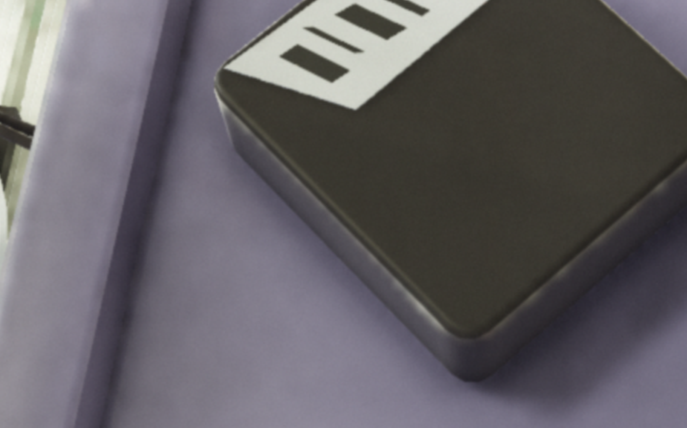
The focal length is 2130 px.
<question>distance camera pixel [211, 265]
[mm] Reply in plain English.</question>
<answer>Pixel [211, 265] appears at a camera distance of 615 mm.</answer>
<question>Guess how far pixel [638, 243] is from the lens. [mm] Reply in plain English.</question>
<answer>The camera is separated from pixel [638, 243] by 599 mm.</answer>
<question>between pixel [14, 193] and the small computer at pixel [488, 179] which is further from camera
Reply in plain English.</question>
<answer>Between pixel [14, 193] and the small computer at pixel [488, 179], the more distant from the lens is pixel [14, 193].</answer>
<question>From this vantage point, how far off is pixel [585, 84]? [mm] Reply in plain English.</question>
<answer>In camera coordinates, pixel [585, 84] has a depth of 584 mm.</answer>
